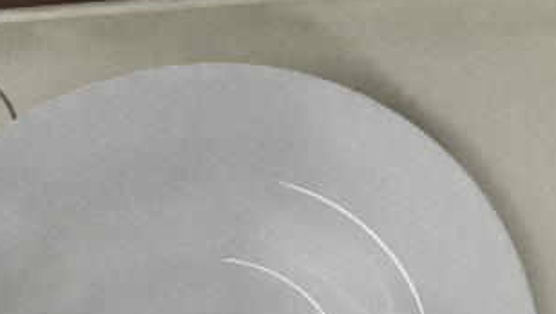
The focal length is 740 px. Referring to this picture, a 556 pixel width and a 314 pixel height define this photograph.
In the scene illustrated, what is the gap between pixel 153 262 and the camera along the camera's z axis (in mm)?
232

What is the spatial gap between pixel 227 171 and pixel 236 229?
0.91 inches

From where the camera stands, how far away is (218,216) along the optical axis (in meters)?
0.231

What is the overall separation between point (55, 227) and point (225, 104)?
6.1cm

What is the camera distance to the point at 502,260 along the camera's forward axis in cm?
24.9

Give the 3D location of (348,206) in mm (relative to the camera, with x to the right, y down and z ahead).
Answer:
(22, 15, 236)

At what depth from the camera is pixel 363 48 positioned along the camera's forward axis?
0.258 metres

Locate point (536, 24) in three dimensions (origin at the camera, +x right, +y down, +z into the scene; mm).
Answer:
(84, -43, 258)

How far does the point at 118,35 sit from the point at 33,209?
0.079 metres

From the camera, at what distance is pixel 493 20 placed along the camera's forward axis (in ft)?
0.845

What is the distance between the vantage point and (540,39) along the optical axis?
25.8cm

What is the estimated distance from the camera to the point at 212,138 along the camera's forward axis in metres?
0.218

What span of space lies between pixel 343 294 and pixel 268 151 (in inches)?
2.36

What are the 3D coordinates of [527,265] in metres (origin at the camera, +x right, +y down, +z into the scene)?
(0.085, 0.038, 0.265)

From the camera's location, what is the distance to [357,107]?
22.7 centimetres

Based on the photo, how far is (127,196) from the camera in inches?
8.44
